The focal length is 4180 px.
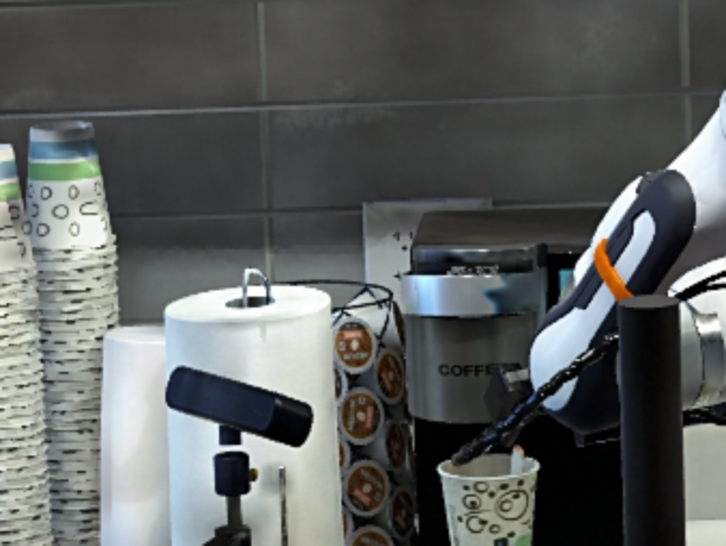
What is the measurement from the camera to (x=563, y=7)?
12.997 ft

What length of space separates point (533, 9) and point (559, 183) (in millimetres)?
169

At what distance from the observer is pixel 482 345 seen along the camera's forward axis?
11.622 feet

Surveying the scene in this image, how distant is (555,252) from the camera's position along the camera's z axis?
3.643 metres

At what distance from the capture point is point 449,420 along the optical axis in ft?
11.680

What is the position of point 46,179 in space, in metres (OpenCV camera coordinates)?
(-0.294, -0.087, 3.884)

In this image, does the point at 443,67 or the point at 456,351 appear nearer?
the point at 456,351

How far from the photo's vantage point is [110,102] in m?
4.005

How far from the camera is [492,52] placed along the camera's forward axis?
13.037 ft

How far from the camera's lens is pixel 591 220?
12.442 feet

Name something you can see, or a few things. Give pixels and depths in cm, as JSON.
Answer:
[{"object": "paper cup", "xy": [486, 495], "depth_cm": 356.2}]

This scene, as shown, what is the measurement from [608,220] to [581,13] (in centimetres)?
75.3

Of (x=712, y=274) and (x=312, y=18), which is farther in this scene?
(x=312, y=18)

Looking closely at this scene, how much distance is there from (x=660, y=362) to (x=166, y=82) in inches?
60.02

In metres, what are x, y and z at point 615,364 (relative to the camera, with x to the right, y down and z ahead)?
(0.190, 0.069, 3.137)

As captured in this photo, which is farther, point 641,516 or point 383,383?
point 383,383

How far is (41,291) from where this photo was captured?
390.7 cm

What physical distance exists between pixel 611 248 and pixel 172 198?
98.9cm
